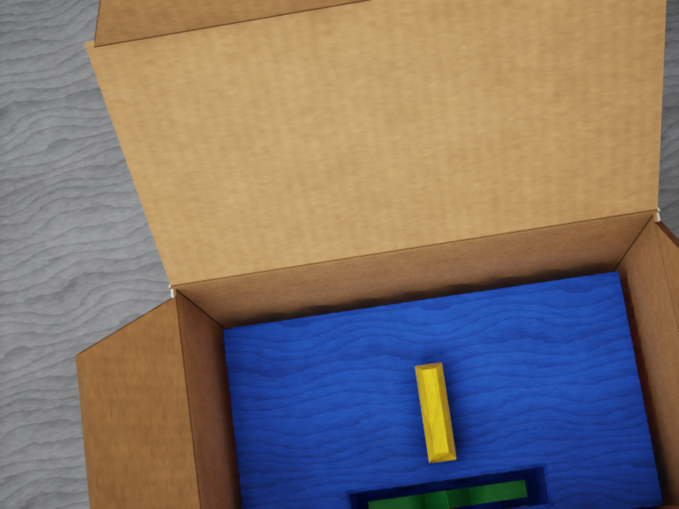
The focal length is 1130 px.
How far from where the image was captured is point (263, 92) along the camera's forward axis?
0.389m

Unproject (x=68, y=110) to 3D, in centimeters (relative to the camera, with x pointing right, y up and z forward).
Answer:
(-15.0, 7.9, 62.3)

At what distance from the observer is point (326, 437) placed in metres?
0.504

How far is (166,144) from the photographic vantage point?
1.317 ft

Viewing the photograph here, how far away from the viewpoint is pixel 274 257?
44.0 centimetres

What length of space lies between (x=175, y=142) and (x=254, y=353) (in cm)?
14.3

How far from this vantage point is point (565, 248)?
480 millimetres

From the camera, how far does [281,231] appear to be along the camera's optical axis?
0.432 metres

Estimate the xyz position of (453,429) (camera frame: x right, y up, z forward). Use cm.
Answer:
(5.0, -7.8, 49.9)

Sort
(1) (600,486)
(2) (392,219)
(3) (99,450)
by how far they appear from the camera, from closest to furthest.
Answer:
(3) (99,450) → (2) (392,219) → (1) (600,486)

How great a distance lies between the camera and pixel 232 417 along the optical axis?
509 mm

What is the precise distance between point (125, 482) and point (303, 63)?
16.0 cm

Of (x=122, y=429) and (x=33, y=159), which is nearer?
(x=122, y=429)

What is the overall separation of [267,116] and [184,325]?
10.4 cm

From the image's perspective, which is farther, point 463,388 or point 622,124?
point 463,388

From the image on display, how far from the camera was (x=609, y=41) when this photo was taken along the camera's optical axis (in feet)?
1.260

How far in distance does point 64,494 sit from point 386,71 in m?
0.309

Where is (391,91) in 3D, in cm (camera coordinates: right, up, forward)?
(1.8, 5.7, 39.2)

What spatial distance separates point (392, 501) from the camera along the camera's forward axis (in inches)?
19.82

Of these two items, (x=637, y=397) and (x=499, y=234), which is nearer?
(x=499, y=234)

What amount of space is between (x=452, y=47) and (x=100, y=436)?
182mm

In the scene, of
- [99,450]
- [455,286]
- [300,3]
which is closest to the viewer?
[300,3]
